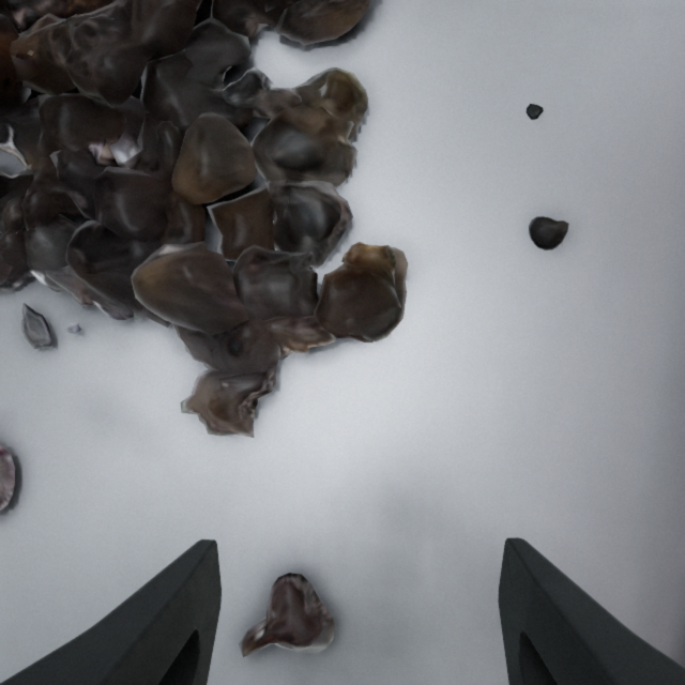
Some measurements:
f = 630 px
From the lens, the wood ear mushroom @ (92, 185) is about 9.4 inches away.
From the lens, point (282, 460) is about 9.7 inches away.
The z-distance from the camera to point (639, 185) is 10.1 inches.
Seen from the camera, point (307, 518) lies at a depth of 9.6 inches.
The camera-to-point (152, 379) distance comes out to 9.9 inches.
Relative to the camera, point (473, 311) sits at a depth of 9.9 inches.
